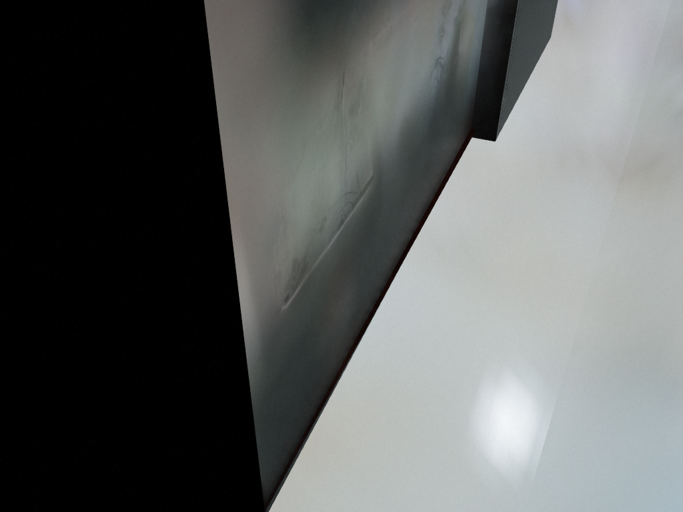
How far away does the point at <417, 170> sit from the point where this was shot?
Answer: Roughly 1.88 m.
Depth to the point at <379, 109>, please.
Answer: Maybe 1.42 m.
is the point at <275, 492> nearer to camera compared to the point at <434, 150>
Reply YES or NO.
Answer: YES
